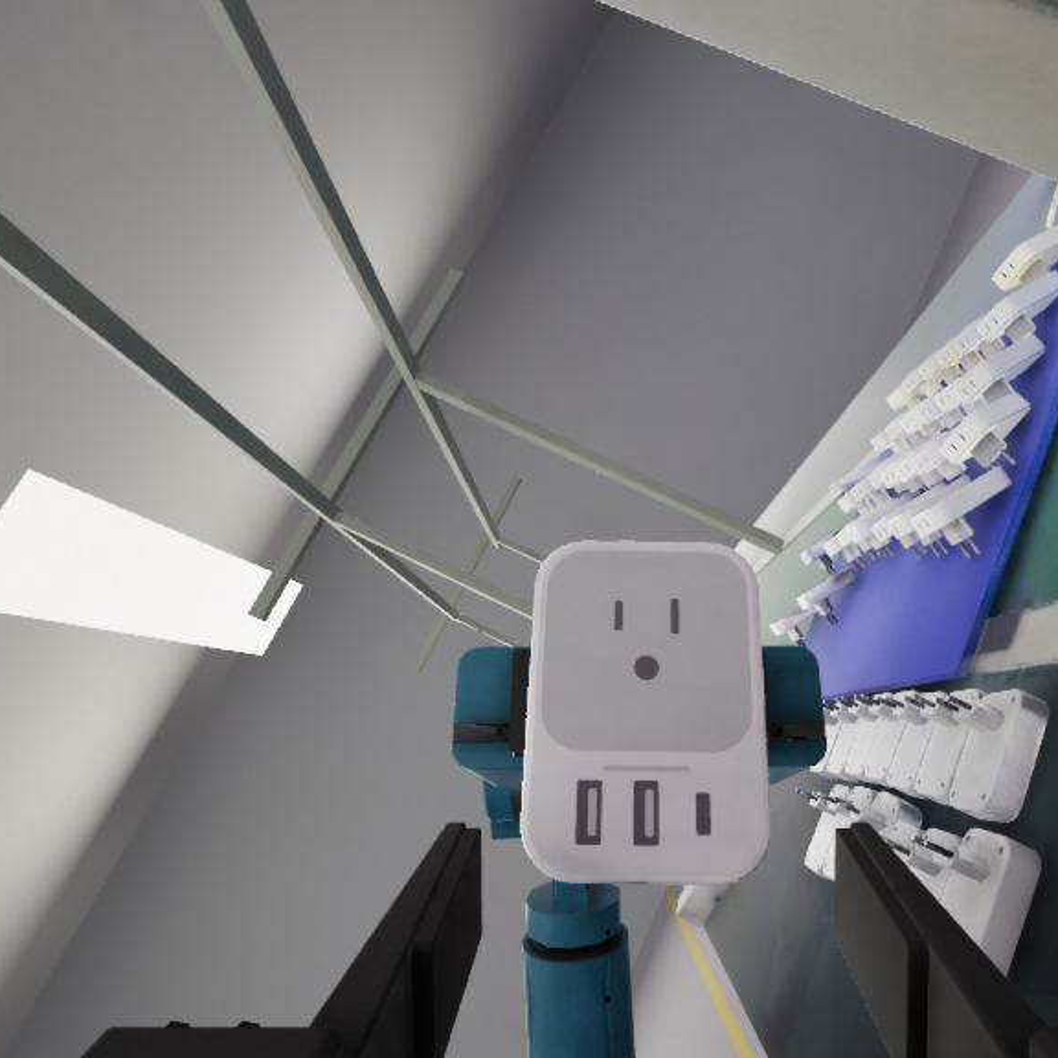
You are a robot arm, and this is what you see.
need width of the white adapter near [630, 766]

5.9 cm

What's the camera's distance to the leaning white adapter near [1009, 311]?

81.0 cm or so.

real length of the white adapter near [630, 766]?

About 8.3 cm.

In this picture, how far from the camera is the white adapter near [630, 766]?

Somewhere near 19.0 cm.

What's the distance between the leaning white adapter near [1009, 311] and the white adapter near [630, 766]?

It's about 78.7 cm.

